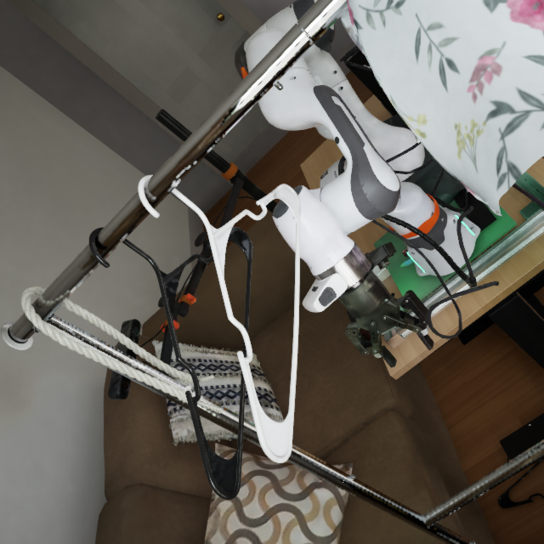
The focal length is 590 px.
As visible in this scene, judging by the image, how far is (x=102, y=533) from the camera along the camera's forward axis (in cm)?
178.9

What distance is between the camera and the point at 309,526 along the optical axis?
157.5 cm

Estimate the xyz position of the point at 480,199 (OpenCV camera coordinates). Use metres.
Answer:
(0.198, -0.069, 0.556)

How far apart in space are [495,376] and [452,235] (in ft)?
3.039

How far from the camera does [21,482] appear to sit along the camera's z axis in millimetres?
2009

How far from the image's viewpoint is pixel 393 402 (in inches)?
71.33

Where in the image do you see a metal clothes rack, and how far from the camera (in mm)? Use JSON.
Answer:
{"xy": [274, 62], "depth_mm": 522}

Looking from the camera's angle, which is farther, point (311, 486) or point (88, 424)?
point (88, 424)

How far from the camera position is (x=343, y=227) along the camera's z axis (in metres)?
1.000

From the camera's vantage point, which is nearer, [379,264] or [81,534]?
[379,264]

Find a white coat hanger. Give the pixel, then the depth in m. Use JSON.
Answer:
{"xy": [274, 444], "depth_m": 0.544}

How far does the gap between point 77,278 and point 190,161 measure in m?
0.181

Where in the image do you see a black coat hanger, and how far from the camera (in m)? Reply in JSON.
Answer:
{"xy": [230, 477], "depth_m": 0.572}

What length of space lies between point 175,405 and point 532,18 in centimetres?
172.5

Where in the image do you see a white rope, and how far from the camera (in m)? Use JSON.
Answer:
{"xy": [72, 342], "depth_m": 0.636}

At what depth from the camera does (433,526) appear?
1.048 meters

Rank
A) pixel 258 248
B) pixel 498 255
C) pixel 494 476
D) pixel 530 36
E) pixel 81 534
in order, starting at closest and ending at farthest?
pixel 530 36
pixel 494 476
pixel 498 255
pixel 81 534
pixel 258 248

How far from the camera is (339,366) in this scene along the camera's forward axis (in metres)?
2.028

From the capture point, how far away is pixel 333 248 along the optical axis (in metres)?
0.943

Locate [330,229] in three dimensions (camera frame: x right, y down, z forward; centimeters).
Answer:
(9.3, -6.9, 94.0)

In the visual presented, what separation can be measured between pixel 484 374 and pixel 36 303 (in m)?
1.855
